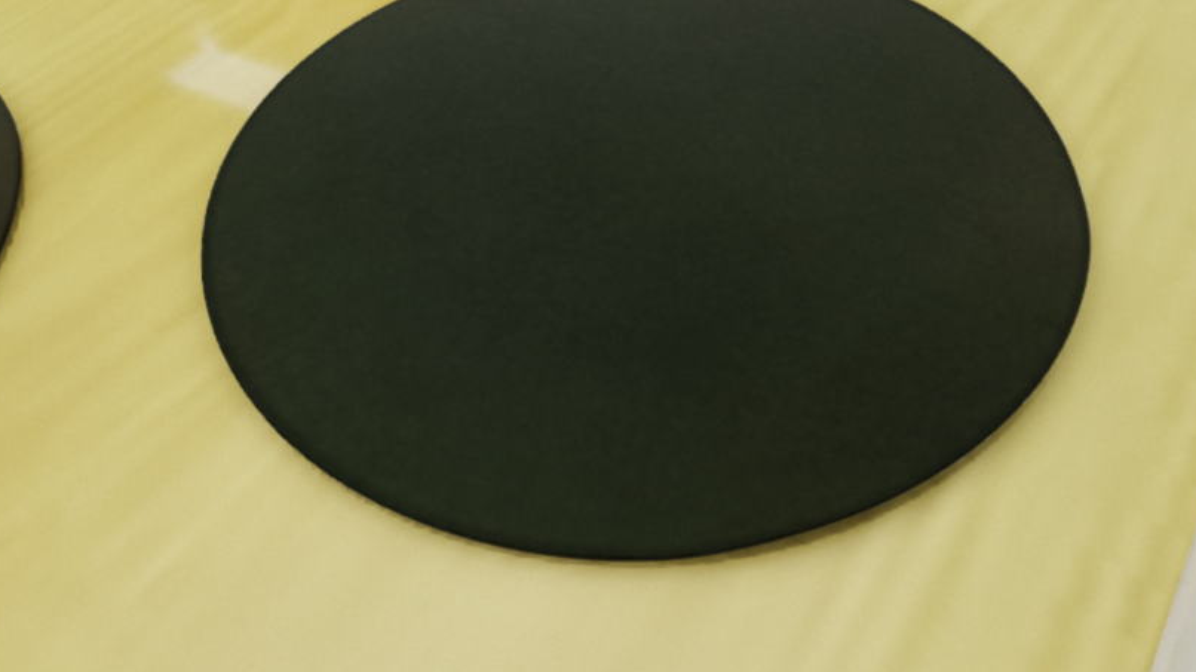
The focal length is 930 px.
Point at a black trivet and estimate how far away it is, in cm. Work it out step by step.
Pixel: (721, 254)
Edges: (200, 252), (1090, 252)
Apparent span = 1090 - 200 = 890 px
True span: about 17.4 cm
Distance = focal length * true span / apparent span = 930 * 17.4 / 890 = 18.2 cm
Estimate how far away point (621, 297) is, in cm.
17.7
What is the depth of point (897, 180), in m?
0.193
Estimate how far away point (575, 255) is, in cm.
18.4
